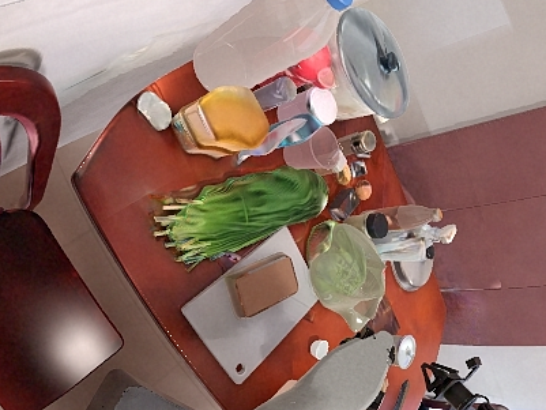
* **the surface at (245, 282) → the large water bottle @ (266, 23) length:** 45 centimetres.
* **farther from lens, the white cutting board @ (206, 315) or the large water bottle @ (266, 23):** The white cutting board.
* **3D distance between the surface at (289, 198) and the white cutting board @ (206, 315):** 29 centimetres.
